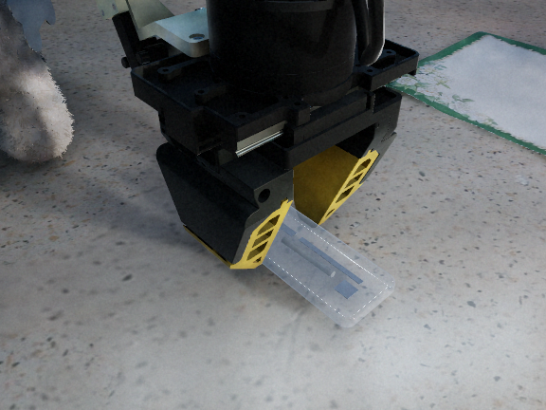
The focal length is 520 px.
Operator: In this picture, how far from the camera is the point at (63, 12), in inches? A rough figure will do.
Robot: 21 inches.
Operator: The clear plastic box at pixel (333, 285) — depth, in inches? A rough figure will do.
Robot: 9 inches.
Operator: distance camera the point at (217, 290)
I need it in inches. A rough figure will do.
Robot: 10 inches.
